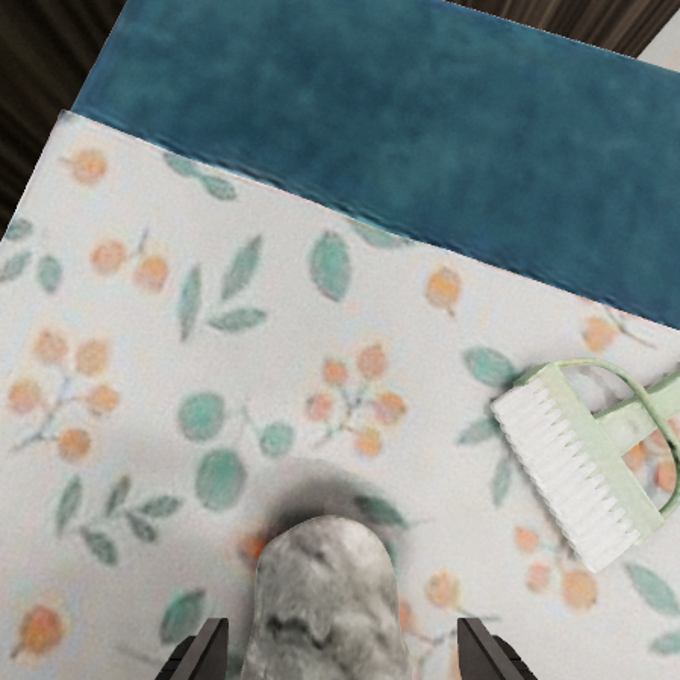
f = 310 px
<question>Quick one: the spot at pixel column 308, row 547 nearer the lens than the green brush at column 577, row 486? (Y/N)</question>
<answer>Y.</answer>
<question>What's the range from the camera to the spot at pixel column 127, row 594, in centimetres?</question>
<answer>Approximately 14.5cm.</answer>
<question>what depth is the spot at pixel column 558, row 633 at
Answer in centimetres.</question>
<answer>Approximately 15.0cm.</answer>
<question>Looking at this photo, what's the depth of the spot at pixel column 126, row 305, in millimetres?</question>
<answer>Approximately 189mm.</answer>
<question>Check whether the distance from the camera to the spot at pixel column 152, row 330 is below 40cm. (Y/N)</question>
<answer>Y.</answer>
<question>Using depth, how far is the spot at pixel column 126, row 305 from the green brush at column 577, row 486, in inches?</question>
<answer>Approximately 11.0in.</answer>
